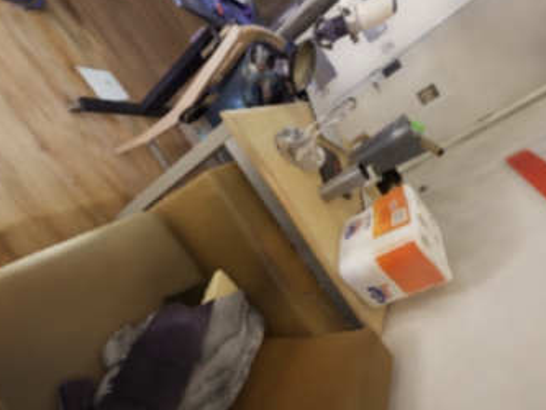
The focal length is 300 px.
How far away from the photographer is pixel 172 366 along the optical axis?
2.349 ft

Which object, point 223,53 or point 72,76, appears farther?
point 72,76

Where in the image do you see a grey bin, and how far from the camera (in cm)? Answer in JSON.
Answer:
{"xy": [395, 146], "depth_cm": 131.2}

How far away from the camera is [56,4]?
1.713m

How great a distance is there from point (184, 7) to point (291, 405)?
1218mm

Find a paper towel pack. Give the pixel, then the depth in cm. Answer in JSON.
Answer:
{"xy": [400, 248], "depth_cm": 83.3}

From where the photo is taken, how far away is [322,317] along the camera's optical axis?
0.949 meters

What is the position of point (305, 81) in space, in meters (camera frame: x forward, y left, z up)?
(1.248, -0.157, 0.536)

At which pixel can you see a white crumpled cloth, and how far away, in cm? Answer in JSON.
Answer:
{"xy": [313, 153], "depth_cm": 110.1}

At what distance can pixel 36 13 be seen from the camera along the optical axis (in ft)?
5.277

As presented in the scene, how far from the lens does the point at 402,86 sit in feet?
8.421

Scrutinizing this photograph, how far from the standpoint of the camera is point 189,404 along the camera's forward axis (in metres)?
0.718

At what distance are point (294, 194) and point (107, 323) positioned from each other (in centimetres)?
57.6

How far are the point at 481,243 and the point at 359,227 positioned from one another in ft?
1.604

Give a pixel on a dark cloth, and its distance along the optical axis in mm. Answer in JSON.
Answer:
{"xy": [131, 399], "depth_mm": 659}

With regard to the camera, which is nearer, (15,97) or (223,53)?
(223,53)

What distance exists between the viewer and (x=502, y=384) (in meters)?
0.577

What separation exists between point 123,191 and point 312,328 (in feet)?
3.473

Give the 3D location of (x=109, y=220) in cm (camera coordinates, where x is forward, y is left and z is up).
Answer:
(139.5, 63.8, -5.3)

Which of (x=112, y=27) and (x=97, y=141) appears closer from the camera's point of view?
(x=97, y=141)

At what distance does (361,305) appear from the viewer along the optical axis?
98.3cm
